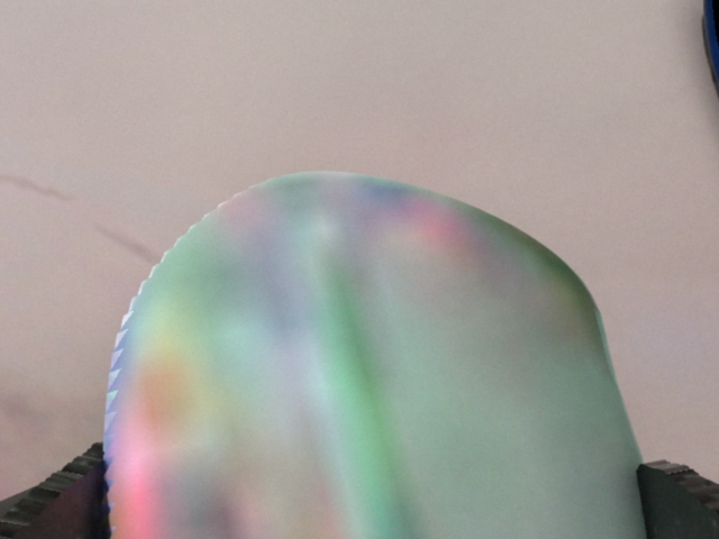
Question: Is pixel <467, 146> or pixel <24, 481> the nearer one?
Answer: Pixel <24, 481>.

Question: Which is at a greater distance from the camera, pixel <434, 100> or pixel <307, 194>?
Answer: Pixel <434, 100>.

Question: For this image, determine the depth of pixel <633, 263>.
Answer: Approx. 220 mm.

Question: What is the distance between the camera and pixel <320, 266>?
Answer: Approx. 103 mm.

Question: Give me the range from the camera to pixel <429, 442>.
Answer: Approx. 95 mm.

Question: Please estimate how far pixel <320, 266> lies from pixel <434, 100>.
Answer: Approx. 158 mm.

